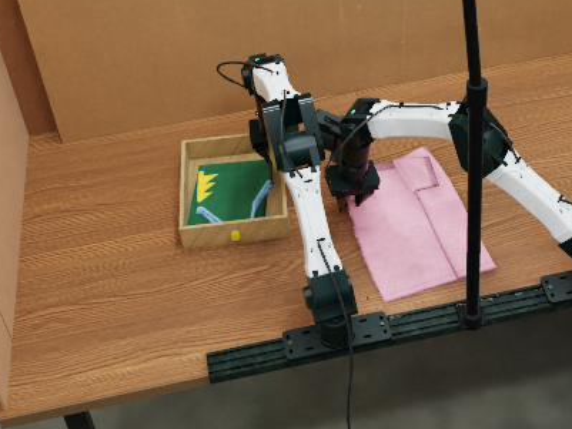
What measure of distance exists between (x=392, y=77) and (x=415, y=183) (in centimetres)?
38.2

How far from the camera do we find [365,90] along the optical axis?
8.700ft

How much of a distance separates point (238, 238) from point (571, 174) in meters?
0.735

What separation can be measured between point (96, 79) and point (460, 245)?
2.985ft

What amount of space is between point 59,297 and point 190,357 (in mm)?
328

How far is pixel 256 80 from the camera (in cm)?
211.7

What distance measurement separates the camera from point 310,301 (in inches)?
78.69

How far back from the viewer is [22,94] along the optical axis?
2.576 meters

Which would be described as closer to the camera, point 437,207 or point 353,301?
point 353,301

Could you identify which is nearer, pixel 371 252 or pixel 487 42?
pixel 371 252

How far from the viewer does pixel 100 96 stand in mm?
2549

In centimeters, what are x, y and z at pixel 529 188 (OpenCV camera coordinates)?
(44.5, -4.6, 197.8)

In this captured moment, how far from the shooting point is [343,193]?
220.3cm

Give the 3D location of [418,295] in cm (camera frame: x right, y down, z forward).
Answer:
(26.0, 16.0, 215.3)

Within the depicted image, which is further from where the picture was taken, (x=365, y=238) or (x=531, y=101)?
(x=531, y=101)

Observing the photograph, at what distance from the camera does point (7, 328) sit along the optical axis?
2171mm

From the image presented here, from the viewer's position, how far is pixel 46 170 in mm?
2555
